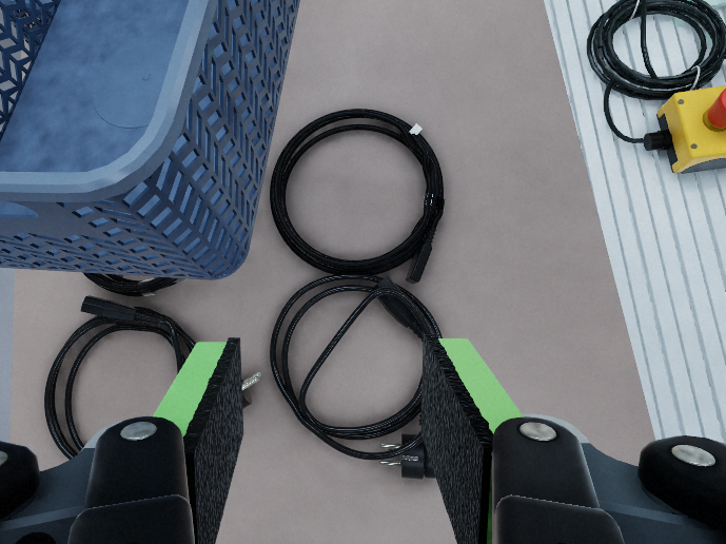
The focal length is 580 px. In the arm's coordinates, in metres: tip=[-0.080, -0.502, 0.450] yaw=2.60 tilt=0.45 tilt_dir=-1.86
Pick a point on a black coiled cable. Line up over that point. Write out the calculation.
Black coiled cable: at (410, 457)
Where the gripper would land: (379, 390)
Error right in the image ≈ 0.025 m
Error up in the image ≈ -0.053 m
Image right, in the arm's axes = (cos(yaw), sin(yaw)) = (cos(2.60), sin(2.60)) = (-0.857, 0.516)
Image up, in the arm's axes = (-sin(yaw), cos(yaw)) = (-0.516, -0.857)
Move = error right × image right + error up × image up = 0.025 × (-0.857, 0.516) + (-0.053) × (-0.516, -0.857) = (0.006, 0.058) m
New position = tip + move = (-0.080, -0.502) + (0.006, 0.058) = (-0.074, -0.444) m
Length of the move = √(0.006² + 0.058²) = 0.058 m
Lined up to begin with (within 0.02 m)? 0.058 ≥ 0.02, so no
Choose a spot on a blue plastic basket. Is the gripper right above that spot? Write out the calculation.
Blue plastic basket: at (162, 155)
Where the gripper would land: (379, 390)
Error right in the image ≈ -0.059 m
Error up in the image ≈ 0.073 m
Image right, in the arm's axes = (cos(yaw), sin(yaw)) = (cos(2.60), sin(2.60)) = (-0.857, 0.516)
Image up, in the arm's axes = (-sin(yaw), cos(yaw)) = (-0.516, -0.857)
Move = error right × image right + error up × image up = -0.059 × (-0.857, 0.516) + 0.073 × (-0.516, -0.857) = (0.013, -0.093) m
New position = tip + move = (-0.080, -0.502) + (0.013, -0.093) = (-0.067, -0.595) m
Length of the move = √(0.013² + (-0.093)²) = 0.094 m
Lined up (within 0.02 m)? 0.094 ≥ 0.02, so no
